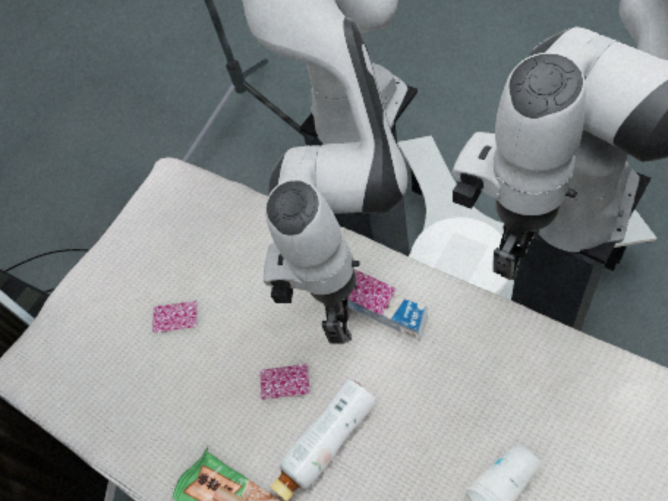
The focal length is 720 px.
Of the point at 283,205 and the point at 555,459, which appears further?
the point at 555,459

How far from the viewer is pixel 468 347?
4.105 ft

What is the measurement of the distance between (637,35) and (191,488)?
96.0 centimetres

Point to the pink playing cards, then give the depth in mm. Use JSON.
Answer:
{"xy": [286, 381], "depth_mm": 1265}

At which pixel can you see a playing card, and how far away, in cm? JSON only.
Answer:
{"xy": [173, 317], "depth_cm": 136.2}

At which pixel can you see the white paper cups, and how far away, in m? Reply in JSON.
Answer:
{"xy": [509, 481], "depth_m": 1.077}

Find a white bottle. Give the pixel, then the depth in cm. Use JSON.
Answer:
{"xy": [299, 468], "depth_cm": 113.5}

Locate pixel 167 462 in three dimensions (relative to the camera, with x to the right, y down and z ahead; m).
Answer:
(-0.283, 0.361, 1.227)

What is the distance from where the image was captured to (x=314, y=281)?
997mm

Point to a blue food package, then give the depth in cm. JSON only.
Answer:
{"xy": [402, 309], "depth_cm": 125.6}

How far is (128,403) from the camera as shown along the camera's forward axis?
129.0cm

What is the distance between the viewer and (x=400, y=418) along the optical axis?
1210 mm

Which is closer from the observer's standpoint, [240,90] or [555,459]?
[555,459]

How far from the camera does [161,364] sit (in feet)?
4.33

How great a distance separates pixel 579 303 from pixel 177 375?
78.8 cm

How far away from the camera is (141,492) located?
1204 mm

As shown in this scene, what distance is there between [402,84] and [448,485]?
836 millimetres

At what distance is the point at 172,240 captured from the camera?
4.767 ft

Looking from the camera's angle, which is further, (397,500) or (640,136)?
(397,500)

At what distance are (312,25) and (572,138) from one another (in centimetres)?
34.3

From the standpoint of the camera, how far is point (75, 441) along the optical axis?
1261mm

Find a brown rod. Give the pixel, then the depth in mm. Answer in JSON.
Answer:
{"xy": [224, 494], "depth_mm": 1143}

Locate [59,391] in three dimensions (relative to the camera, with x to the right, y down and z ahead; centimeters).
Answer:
(-50.5, 26.0, 131.9)
